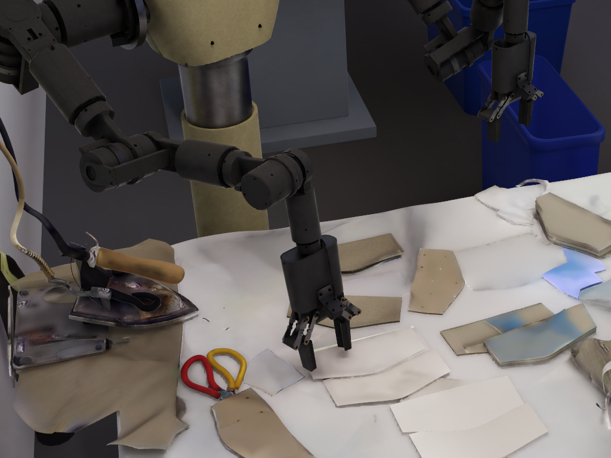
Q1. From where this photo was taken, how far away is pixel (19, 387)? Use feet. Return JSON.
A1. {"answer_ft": 5.9}

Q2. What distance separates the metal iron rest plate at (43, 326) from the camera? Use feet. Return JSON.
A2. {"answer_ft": 6.2}

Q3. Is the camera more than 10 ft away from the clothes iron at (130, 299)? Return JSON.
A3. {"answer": false}

